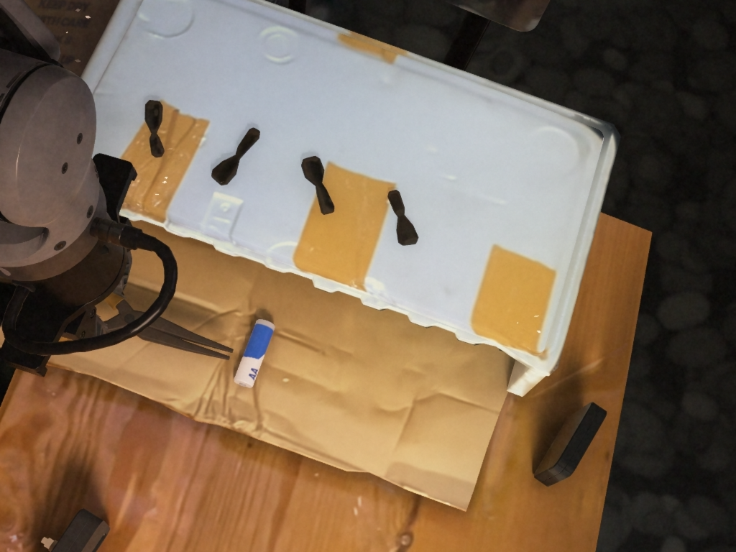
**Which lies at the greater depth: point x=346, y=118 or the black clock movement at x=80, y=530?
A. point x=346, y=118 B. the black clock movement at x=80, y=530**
A.

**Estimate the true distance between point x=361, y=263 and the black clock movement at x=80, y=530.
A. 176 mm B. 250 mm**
B.

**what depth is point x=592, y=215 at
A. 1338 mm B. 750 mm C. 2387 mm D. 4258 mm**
B.

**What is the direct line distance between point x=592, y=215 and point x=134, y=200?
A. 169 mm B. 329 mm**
B.

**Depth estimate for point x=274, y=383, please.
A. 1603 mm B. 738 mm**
B.

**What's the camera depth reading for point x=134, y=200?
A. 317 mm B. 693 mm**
B.

